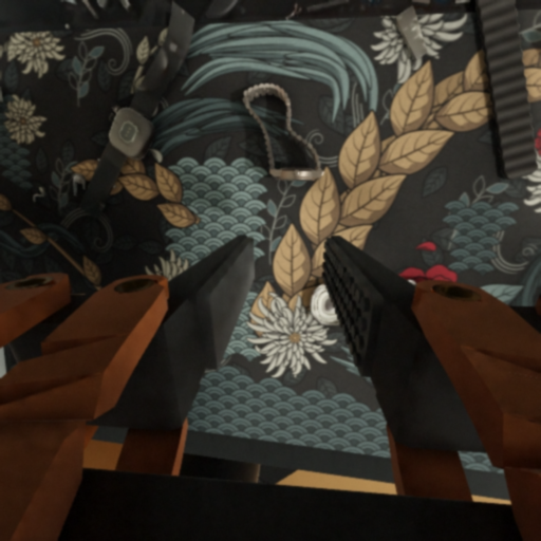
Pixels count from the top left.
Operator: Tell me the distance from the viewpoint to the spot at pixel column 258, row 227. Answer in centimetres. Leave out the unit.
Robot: 19.1
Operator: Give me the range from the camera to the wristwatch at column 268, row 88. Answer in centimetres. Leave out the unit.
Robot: 16.4
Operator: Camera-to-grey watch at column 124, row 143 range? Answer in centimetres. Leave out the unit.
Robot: 18.5
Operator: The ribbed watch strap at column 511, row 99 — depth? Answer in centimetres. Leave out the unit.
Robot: 15.7
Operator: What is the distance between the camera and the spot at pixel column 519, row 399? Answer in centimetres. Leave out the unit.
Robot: 1.7
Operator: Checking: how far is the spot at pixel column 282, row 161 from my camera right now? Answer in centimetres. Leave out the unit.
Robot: 18.2
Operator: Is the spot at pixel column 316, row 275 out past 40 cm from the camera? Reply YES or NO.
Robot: NO.
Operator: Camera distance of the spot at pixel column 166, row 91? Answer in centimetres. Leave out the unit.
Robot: 18.4
